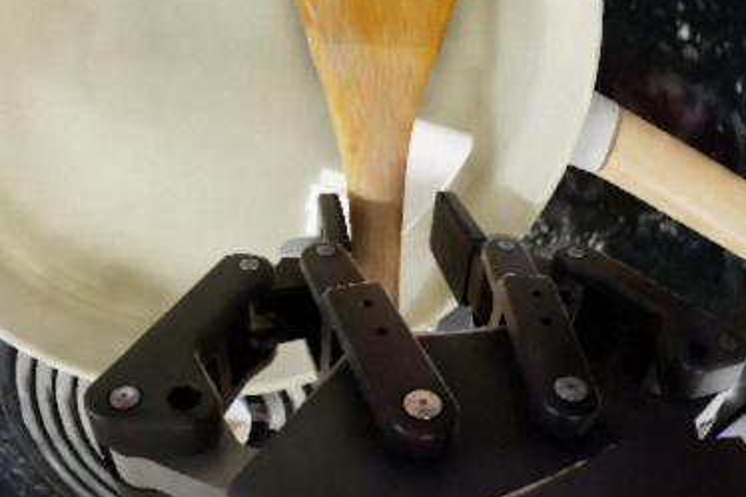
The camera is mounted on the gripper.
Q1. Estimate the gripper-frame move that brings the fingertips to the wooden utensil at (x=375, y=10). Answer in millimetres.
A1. right by 1, up by 66, forward by 34

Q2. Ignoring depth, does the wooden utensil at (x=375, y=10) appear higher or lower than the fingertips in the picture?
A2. Higher

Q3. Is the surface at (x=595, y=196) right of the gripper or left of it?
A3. right

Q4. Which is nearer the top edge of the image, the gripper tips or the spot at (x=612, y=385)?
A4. The gripper tips

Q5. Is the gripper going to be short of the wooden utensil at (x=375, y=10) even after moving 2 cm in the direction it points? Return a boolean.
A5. True

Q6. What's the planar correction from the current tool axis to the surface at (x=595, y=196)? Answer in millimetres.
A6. right by 120, down by 17

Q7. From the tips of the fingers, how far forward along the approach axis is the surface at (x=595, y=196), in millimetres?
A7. 51

